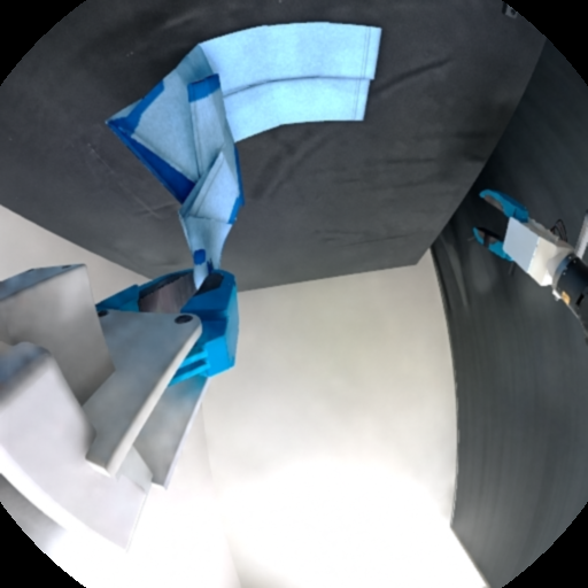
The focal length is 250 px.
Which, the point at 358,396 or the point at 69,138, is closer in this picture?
the point at 69,138

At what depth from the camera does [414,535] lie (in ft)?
2.208

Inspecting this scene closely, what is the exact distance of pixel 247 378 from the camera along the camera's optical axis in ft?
3.452

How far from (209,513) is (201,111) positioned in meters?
1.432

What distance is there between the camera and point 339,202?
54.4 centimetres

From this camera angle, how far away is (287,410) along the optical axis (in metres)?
0.979

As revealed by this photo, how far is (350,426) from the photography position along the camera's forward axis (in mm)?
904

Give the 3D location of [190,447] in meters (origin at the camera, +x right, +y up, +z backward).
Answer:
(-0.460, -0.678, -0.886)

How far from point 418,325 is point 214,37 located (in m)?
1.078

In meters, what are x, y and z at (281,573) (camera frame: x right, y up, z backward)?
(-0.066, -1.533, -0.728)

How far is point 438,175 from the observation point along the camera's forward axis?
0.439 meters

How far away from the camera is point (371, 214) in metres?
0.598

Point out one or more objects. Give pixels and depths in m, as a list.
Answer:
- polo shirt [261,80]: 0.231 m

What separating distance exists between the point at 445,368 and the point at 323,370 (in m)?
0.522

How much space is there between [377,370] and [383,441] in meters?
0.313

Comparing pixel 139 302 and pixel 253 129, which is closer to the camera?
pixel 139 302

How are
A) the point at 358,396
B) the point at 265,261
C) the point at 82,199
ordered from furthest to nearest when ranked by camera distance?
the point at 358,396
the point at 265,261
the point at 82,199

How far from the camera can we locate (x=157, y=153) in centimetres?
12.1
